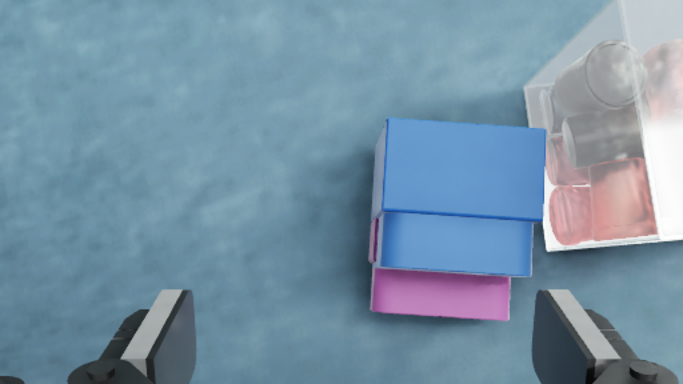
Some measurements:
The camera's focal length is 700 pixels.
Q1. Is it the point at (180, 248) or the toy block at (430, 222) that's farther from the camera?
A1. point at (180, 248)

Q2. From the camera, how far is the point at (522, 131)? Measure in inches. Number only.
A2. 11

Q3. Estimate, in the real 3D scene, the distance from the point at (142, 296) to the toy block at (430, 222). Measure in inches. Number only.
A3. 6

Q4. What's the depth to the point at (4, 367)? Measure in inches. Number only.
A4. 13

